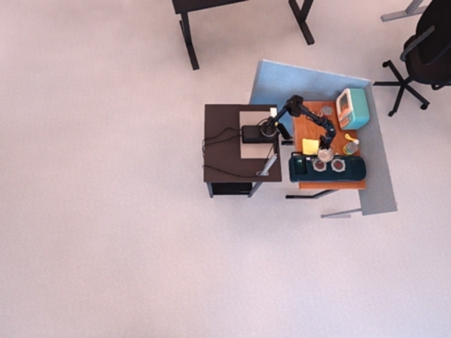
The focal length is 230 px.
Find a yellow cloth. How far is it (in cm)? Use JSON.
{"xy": [310, 145], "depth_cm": 146.2}
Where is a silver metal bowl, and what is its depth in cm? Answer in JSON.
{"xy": [325, 155], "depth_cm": 138.2}
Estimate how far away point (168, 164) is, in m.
2.164
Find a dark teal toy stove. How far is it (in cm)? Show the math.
Location: (309, 167)
Edge pixels: (288, 167), (365, 167)
Span in pixels = 365 - 288 = 77 px
Real span ≈ 46.2 cm
Depth = focal length * real span / span in pixels = 230 * 46.2 / 77 = 138.0 cm
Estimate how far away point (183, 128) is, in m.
2.266
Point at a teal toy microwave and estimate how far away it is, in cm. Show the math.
Location: (349, 106)
Edge pixels: (349, 88), (355, 129)
Span in pixels = sqrt((355 - 349)^2 + (129 - 88)^2) = 41 px
Real span ≈ 25.2 cm
Depth = focal length * real span / span in pixels = 230 * 25.2 / 41 = 141.4 cm
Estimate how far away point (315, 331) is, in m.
1.821
